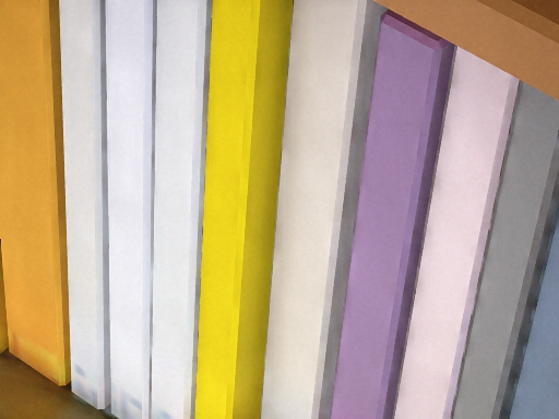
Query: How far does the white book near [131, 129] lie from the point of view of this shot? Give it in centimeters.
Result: 49.7 centimetres.
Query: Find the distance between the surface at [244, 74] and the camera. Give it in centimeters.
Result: 46.1 centimetres.
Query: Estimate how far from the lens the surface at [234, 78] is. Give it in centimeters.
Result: 46.4 centimetres.
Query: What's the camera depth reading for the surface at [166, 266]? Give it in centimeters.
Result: 53.0 centimetres.
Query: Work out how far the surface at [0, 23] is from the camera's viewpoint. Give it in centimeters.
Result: 50.1 centimetres.
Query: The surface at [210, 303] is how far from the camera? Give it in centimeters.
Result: 53.1 centimetres.
